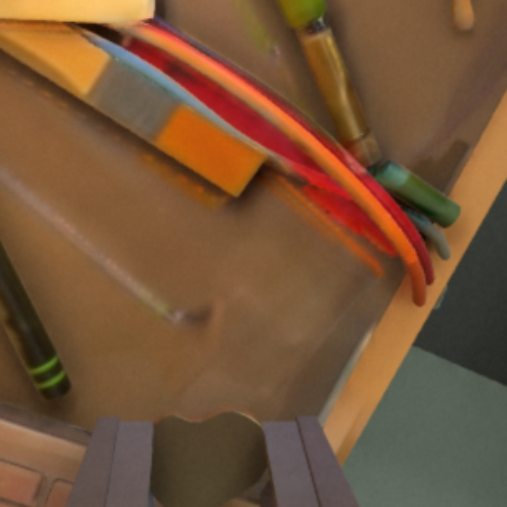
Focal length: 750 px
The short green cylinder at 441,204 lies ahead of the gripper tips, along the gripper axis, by 3.0 cm.
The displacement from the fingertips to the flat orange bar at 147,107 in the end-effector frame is 1.4 cm to the left, 7.6 cm up and 3.0 cm forward.
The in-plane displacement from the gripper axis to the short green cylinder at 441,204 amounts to 5.7 cm to the right and 5.2 cm up.
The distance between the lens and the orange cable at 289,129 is 16.7 cm.
